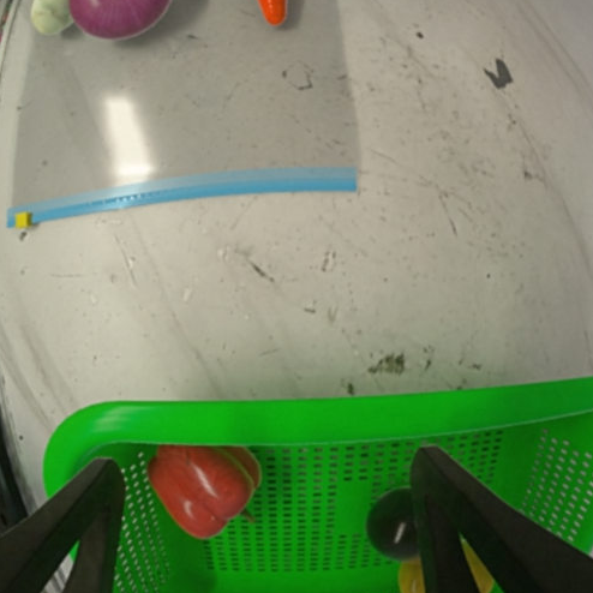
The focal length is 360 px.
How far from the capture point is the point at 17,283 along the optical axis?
0.749 feet

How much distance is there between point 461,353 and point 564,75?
0.283 m

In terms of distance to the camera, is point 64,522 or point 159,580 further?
point 159,580

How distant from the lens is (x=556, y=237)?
241 mm

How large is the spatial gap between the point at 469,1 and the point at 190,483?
0.435 meters

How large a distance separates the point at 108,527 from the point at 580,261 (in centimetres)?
35.4

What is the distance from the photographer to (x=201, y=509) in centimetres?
18.5

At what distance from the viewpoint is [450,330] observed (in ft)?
0.800

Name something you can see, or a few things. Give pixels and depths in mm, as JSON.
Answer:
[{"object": "red bell pepper", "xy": [184, 473], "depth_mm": 188}]

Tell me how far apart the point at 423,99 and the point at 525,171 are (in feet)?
0.316

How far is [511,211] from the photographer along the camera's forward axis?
0.239 m

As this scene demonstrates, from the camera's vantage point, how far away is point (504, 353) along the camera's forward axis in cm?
24.7

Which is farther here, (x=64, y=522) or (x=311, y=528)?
(x=311, y=528)

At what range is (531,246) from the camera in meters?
0.241

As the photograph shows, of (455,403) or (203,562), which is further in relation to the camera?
(203,562)

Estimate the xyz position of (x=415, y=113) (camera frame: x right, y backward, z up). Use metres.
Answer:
(0.088, -0.230, 0.133)

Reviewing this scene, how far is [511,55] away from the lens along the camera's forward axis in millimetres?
228

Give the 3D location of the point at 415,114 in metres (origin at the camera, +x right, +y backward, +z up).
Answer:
(0.088, -0.230, 0.132)
